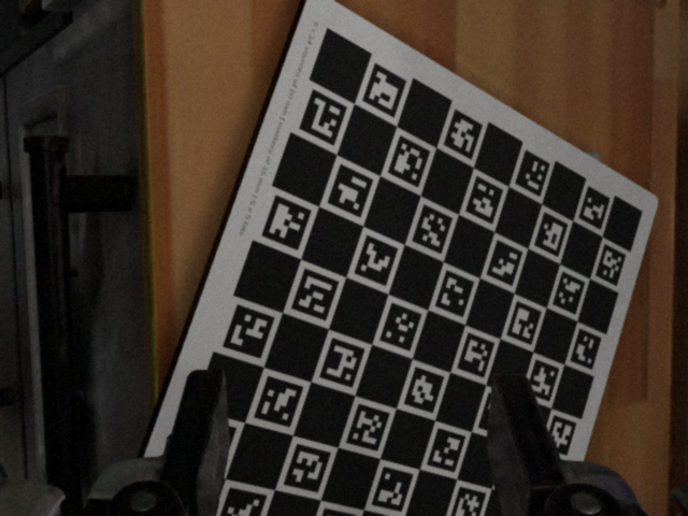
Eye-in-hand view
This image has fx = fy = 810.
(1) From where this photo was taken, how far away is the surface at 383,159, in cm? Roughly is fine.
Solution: around 30 centimeters
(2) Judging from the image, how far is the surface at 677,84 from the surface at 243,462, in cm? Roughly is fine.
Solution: around 28 centimeters
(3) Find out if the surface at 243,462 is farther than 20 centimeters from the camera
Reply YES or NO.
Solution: YES
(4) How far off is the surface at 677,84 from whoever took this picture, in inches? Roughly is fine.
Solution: around 16 inches
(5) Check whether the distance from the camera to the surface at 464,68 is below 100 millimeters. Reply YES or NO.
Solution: NO
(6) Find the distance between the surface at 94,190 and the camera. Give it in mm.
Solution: around 310 millimeters
